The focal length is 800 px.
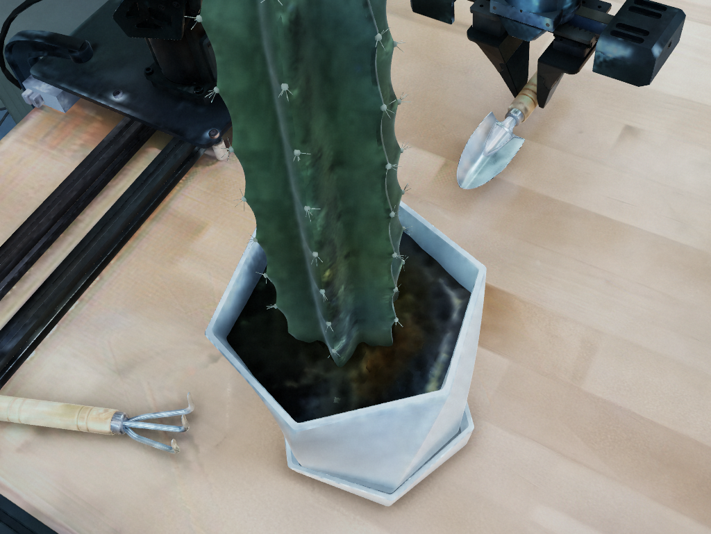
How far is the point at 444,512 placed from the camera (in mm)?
484

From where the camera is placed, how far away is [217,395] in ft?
1.795

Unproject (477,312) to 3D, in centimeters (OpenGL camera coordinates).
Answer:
(6.4, -2.4, -42.0)

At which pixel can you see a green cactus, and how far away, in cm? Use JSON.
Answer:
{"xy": [321, 110], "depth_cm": 27.4}

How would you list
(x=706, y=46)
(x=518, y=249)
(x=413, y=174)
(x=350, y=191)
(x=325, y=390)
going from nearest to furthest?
(x=350, y=191) < (x=325, y=390) < (x=518, y=249) < (x=413, y=174) < (x=706, y=46)

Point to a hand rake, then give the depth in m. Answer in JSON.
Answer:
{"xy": [47, 415], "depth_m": 0.535}

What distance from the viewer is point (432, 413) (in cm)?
39.0

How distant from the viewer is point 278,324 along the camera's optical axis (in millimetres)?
432

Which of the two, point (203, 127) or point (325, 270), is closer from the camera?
point (325, 270)

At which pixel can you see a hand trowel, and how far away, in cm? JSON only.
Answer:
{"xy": [487, 160], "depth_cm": 60.5}

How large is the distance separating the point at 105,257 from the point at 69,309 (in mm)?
48

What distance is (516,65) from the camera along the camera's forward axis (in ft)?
1.984

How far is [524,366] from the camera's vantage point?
533 mm

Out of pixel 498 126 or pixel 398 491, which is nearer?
pixel 398 491

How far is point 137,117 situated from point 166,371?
238mm

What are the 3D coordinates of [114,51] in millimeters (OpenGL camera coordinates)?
(-221, 198, -734)

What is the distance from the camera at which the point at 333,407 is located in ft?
1.325

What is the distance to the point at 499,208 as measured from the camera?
610 millimetres

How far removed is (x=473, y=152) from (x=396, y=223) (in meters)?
0.242

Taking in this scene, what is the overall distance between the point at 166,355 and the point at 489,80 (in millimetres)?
357
